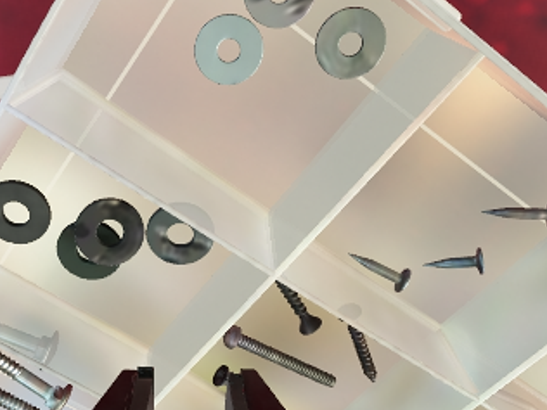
### camera to the surface at column 127, row 377 distance pls
Round it. Use a full sentence.
The photo places the surface at column 127, row 377 at a depth of 0.09 m.

### How far does the camera sit from the dark grey washer located at column 83, row 239? Round it. Use a full sentence.
Along the camera's viewing axis, the dark grey washer located at column 83, row 239 is 0.13 m out.

### Estimate the distance from the camera to the surface at column 334, row 255. Round it. Use a full sentence.
The camera sees the surface at column 334, row 255 at a depth of 0.15 m.

### how about the surface at column 525, row 56, is it farther than 0.054 m from the camera
Answer yes or no.
yes

### Depth estimate for the surface at column 476, row 4, please. Round it. Use a full sentence.
The surface at column 476, row 4 appears at a camera distance of 0.13 m.

### If you measured from the camera, would the surface at column 258, row 44 or the surface at column 130, row 339 be closer? Use a full sentence.
Between the surface at column 130, row 339 and the surface at column 258, row 44, the nearer to the camera turns out to be the surface at column 258, row 44.

### Distance of the surface at column 298, row 362 from camera < 0.3 m? Answer yes or no.
yes

### Give an estimate of the distance between the surface at column 476, row 4 and the dark grey washer located at column 83, row 239. Round it. Use a full sentence.
distance from the surface at column 476, row 4 to the dark grey washer located at column 83, row 239 is roughly 0.10 m

